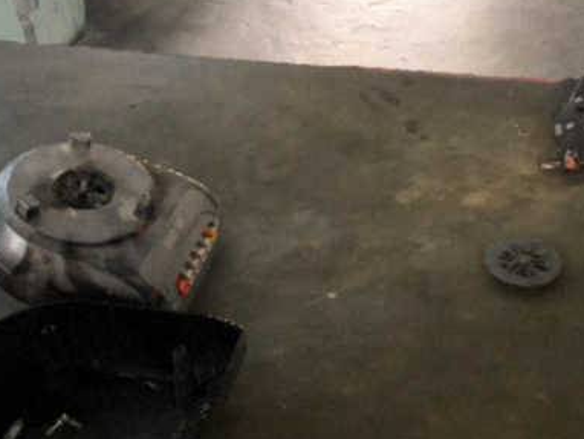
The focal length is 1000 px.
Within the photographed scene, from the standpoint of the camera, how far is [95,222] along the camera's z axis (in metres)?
0.74

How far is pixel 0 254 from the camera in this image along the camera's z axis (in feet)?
2.40

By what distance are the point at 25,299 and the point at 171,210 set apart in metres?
0.13

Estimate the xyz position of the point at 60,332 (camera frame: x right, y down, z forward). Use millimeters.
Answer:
(-162, 79, 711)

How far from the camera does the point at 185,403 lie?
68.1cm

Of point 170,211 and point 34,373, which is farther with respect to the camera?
point 170,211

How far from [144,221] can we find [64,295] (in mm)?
79

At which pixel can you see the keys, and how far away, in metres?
(575, 120), 0.898 metres

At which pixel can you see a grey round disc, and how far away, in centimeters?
[506, 259], 77.6 centimeters

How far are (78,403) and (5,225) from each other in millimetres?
138

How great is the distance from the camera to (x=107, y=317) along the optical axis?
0.70 meters

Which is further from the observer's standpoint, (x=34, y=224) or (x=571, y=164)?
(x=571, y=164)

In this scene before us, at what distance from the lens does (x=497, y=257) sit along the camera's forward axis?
780 mm

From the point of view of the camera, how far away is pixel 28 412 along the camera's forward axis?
2.307 feet

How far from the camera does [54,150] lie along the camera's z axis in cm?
78.2

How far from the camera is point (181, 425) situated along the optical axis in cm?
67.7

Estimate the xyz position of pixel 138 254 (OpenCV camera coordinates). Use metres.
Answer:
(-0.112, 0.025, 0.734)

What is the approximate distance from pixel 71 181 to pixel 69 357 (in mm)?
139

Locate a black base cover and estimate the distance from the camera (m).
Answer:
(141, 373), 0.718 m

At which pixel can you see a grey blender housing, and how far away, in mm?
(130, 251), 734 mm

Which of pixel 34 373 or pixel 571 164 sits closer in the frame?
pixel 34 373
